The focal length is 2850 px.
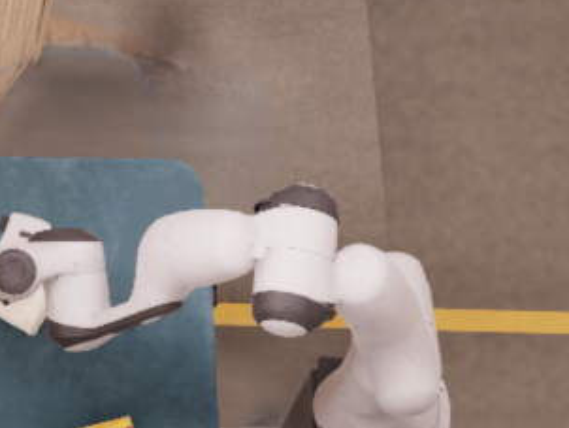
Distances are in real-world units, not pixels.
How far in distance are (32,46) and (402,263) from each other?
4.722 ft

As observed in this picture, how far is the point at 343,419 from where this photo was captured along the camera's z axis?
4512mm

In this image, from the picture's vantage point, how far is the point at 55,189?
468.0 centimetres

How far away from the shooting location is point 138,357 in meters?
4.586

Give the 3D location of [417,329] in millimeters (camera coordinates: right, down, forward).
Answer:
(195, 169, 4185)

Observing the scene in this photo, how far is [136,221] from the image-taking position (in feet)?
15.361

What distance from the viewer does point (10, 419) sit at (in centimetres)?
450.5

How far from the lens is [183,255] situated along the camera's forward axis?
4.014 meters

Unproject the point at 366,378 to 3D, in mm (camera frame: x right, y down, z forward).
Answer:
(126, 252, 4380)

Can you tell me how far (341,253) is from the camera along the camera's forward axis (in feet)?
13.298

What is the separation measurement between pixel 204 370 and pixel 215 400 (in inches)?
2.13

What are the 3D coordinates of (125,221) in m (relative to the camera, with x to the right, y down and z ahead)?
(-0.262, 0.012, 4.678)

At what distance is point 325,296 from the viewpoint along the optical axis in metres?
4.003

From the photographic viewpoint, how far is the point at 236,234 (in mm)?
3987
